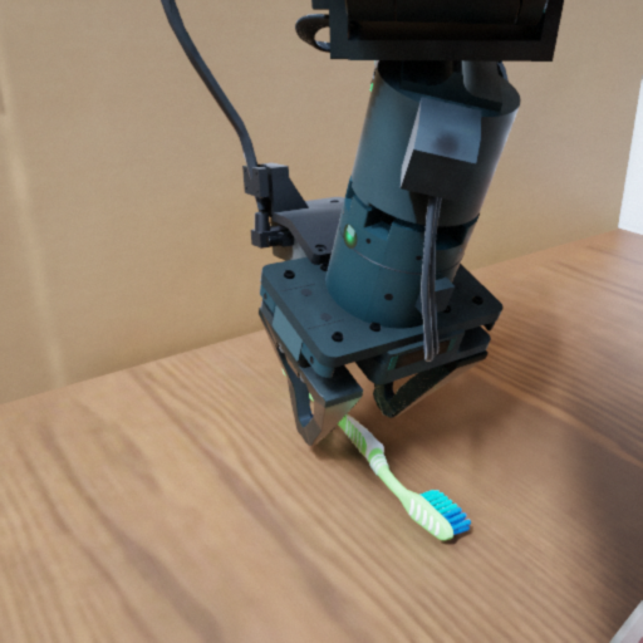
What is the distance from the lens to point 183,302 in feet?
1.68

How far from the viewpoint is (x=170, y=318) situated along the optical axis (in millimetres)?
509

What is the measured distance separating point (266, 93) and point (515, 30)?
10.24 inches

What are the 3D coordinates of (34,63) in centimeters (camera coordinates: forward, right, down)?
(40.7, -15.9, -14.3)

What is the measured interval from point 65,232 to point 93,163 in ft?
0.15

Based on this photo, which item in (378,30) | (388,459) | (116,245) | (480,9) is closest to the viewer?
(480,9)

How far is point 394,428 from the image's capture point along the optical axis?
0.43m

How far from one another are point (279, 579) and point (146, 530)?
0.07 meters

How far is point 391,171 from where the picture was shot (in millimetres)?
282

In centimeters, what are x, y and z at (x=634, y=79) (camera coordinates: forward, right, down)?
(70.6, 30.1, -23.2)

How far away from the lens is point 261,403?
46.1 centimetres

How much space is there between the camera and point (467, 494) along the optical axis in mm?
379

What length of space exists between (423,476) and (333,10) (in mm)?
241

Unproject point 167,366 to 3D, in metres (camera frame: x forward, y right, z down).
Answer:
(0.507, -0.106, 0.031)

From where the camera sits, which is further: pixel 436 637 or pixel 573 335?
pixel 573 335

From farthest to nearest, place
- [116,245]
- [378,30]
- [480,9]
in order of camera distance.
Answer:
[116,245] → [378,30] → [480,9]

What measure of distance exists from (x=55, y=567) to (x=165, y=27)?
1.012 feet

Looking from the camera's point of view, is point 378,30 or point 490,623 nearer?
point 378,30

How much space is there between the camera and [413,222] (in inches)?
11.45

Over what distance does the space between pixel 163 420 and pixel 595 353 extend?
0.30 meters

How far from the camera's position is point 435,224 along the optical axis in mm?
276

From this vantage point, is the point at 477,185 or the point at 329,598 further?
the point at 329,598

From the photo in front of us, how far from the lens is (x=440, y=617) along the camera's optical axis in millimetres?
306
